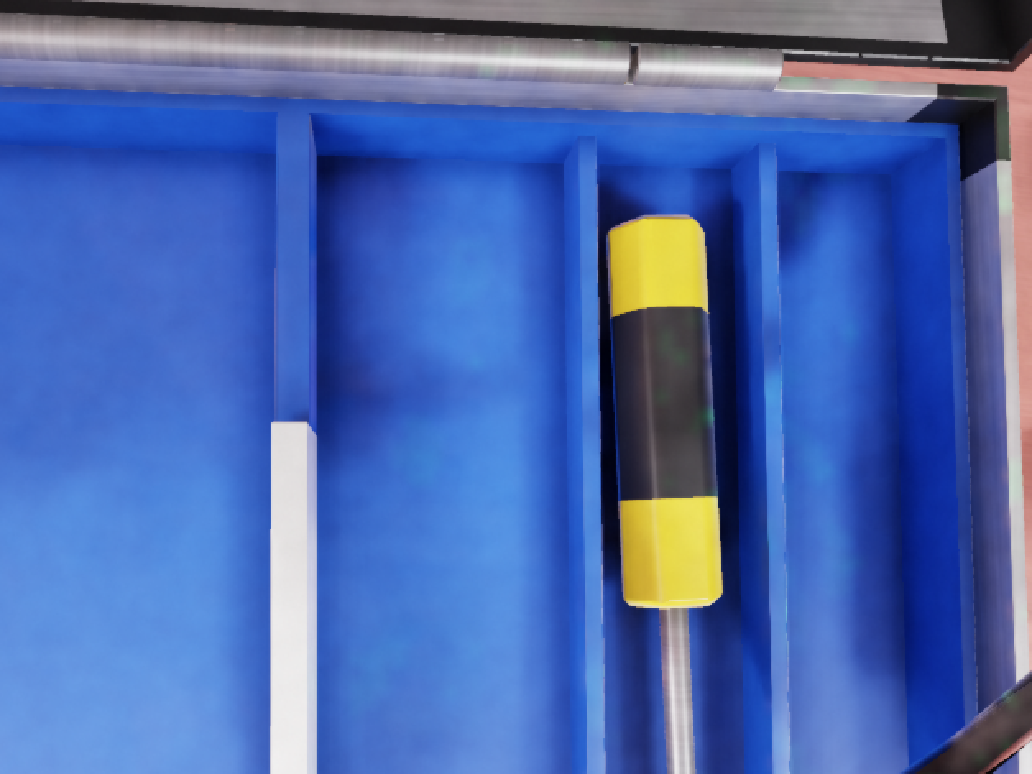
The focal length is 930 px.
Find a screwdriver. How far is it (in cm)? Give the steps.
Position in the image: (643, 252)
Edges: (621, 568), (721, 563)
Size in the image = sqrt((721 - 621)^2 + (568 - 563)^2) = 100 px
Real size ≈ 1.6 cm
Distance = focal length * real size / size in the image = 930 * 1.6 / 100 = 14.9 cm
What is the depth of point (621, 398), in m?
0.149
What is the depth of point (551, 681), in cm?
15.6
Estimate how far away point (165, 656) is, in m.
0.149
